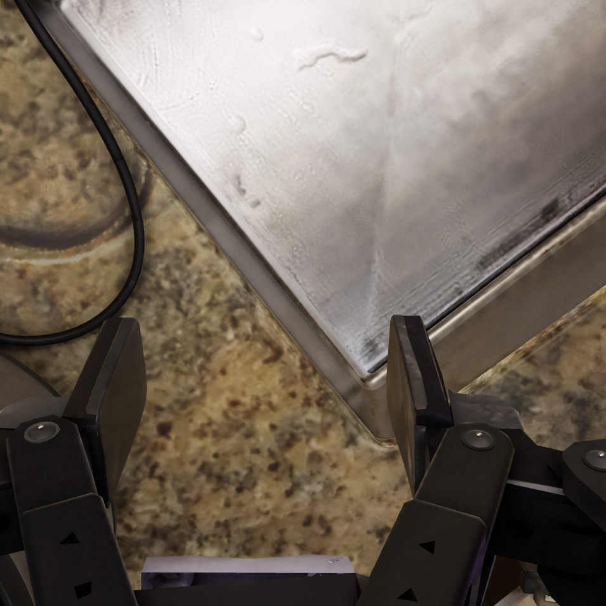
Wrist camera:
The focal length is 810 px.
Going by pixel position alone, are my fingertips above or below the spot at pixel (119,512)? Above
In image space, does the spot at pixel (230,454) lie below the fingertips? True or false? True
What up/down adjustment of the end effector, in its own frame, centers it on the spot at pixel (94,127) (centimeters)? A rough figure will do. Down by 4 centimeters
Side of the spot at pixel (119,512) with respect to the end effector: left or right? Left
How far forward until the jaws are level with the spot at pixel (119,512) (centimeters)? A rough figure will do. Roughly 23 centimeters
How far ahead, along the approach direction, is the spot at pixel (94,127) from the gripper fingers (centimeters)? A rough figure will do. Roughly 31 centimeters
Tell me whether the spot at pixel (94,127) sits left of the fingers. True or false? True
